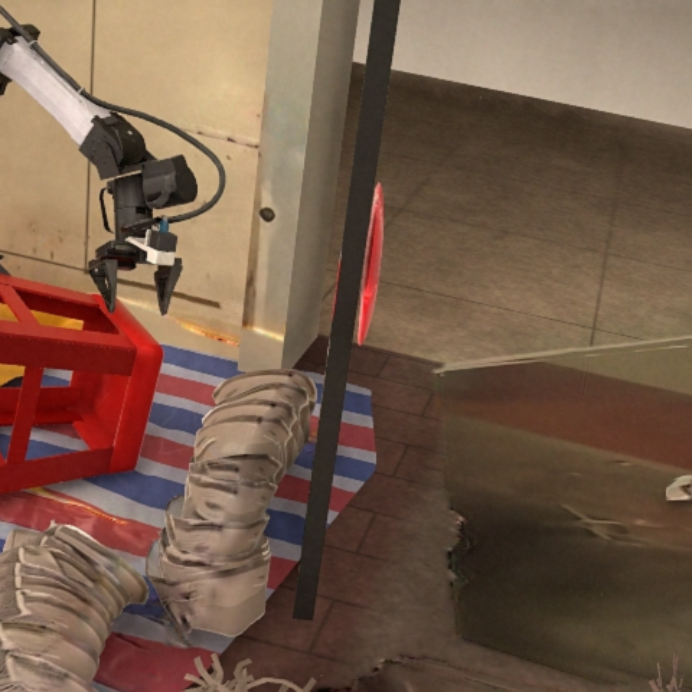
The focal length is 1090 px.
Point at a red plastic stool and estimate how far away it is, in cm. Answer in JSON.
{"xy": [116, 385], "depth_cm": 170.8}
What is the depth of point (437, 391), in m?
2.080
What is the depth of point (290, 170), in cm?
184.5
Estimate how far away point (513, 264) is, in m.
2.841
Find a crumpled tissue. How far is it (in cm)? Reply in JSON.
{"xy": [676, 489], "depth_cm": 183.7}
